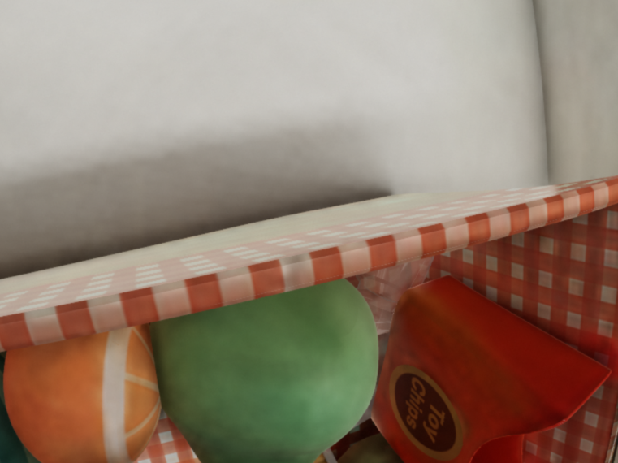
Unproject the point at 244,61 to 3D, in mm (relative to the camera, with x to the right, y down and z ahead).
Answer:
(-22, -58, 176)

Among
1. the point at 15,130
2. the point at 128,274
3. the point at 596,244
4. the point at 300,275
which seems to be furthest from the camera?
the point at 15,130

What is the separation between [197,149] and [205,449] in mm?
97

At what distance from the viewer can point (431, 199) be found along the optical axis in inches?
6.59

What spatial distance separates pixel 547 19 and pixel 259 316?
17.9 centimetres

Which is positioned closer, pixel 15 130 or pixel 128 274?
pixel 128 274

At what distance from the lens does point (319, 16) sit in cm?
18.2

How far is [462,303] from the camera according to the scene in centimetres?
16.4

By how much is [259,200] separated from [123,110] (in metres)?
0.057

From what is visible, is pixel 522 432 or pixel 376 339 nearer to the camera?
pixel 522 432

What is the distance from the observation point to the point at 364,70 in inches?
7.56

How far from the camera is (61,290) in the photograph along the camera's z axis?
103 mm

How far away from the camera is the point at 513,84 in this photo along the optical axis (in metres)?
0.217

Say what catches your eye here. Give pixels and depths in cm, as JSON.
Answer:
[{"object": "red container", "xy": [464, 408], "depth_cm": 14.8}]

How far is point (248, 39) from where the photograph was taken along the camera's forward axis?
0.574 feet

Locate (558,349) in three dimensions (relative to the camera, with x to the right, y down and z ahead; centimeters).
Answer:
(7.2, 3.4, 14.2)

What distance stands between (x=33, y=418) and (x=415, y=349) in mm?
112

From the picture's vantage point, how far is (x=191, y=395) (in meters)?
0.132
